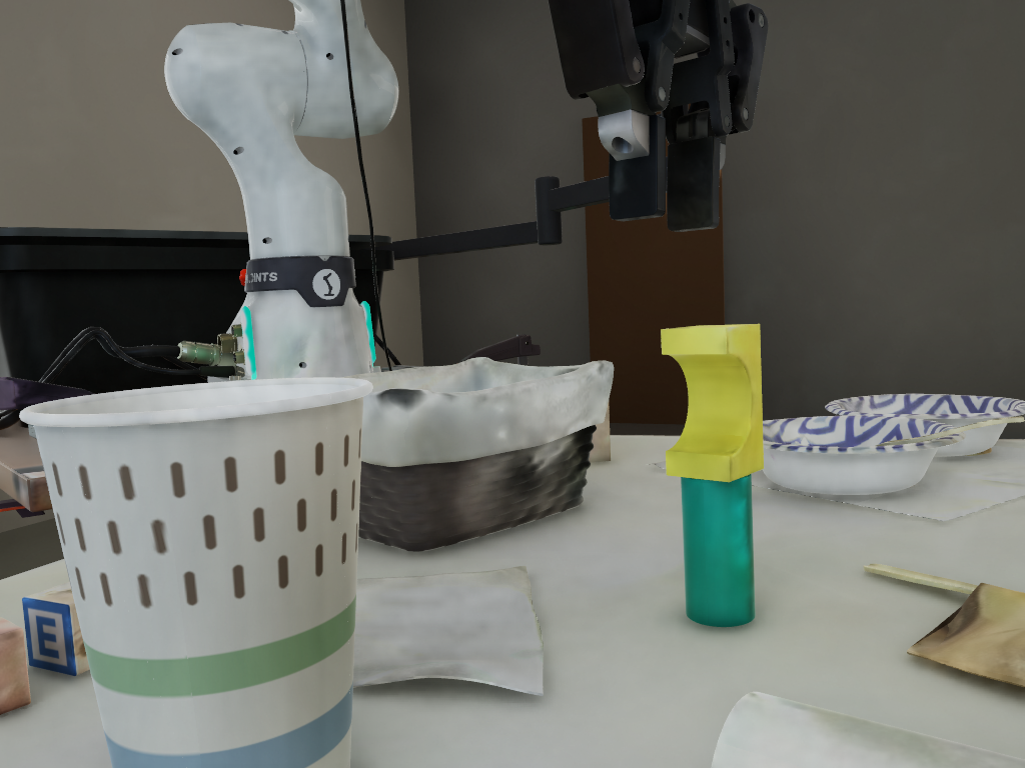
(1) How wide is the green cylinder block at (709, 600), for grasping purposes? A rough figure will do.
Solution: 3 cm.
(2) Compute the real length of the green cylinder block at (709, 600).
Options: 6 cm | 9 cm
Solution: 6 cm
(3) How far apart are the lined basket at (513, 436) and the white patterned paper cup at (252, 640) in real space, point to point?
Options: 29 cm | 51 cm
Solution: 29 cm
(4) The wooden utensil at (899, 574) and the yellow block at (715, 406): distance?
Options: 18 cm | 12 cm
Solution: 12 cm
